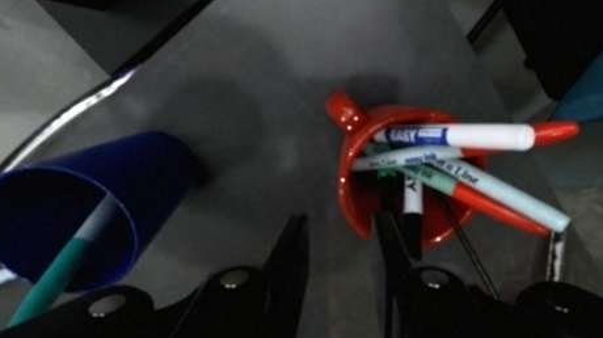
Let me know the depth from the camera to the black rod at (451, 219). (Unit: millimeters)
187 mm or so.
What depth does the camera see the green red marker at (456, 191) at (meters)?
I'd say 0.178 m.
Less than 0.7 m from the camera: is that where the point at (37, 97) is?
No.
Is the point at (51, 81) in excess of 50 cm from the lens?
Yes.
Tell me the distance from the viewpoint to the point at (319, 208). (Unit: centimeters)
The point at (319, 208) sits about 27.9 cm away.
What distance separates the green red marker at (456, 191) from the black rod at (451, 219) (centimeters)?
I'd say 2.1 cm.
